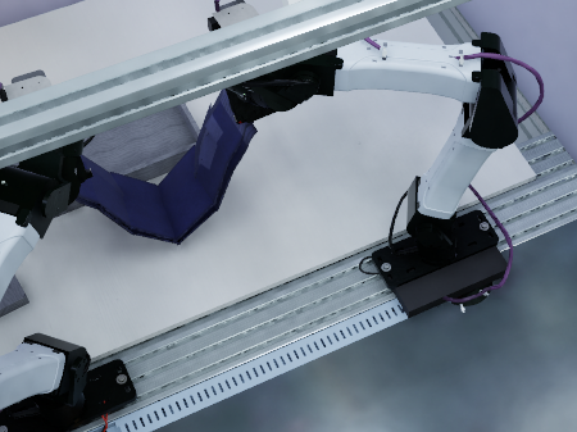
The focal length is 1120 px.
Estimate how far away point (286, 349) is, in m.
1.691
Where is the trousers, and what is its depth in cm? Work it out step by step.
Position in the image: (139, 203)
Endpoints: (102, 213), (248, 144)
Size in pixels = sqrt((248 - 102)**2 + (213 - 144)**2) = 161 px
Real size ~ 23.3 cm
Distance from the camera = focal length * real size / size in pixels = 1120 * 23.3 / 161 = 162.1 cm
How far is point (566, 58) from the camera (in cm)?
181.5
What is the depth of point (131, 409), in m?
1.626
